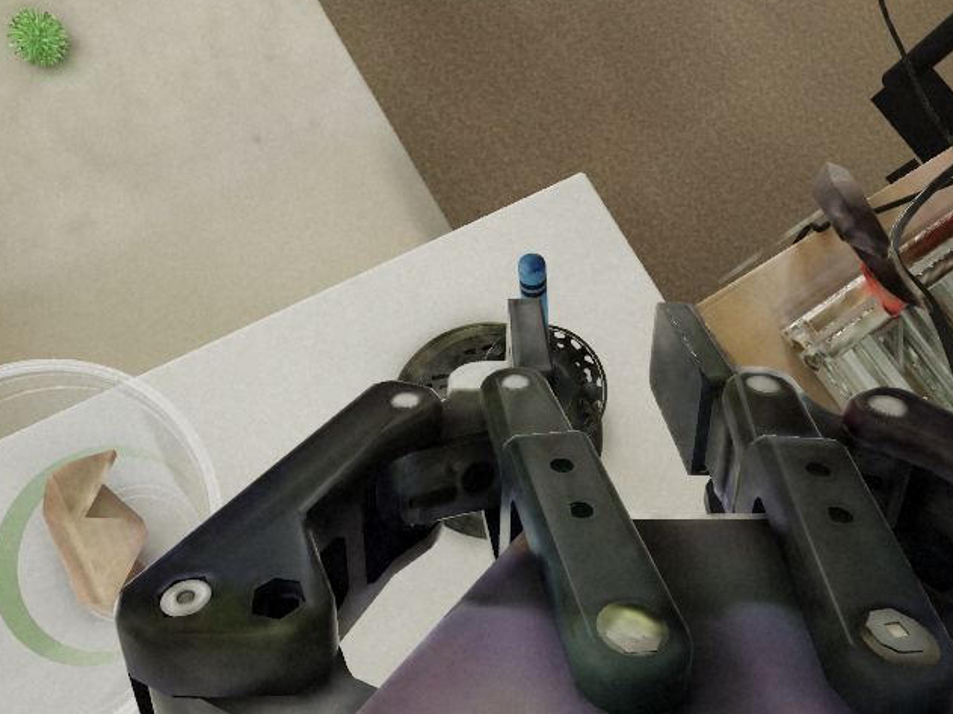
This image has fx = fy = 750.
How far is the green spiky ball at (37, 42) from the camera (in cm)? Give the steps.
Actual span ~ 3.9 cm
Opposite edges: (37, 9), (37, 64)
Span in the image = 64 - 9 = 55 px
Distance = focal length * actual span / span in the image = 750 * 3.9 / 55 = 53.2 cm
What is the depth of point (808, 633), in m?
0.080
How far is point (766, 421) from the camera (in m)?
0.114
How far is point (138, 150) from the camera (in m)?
0.563
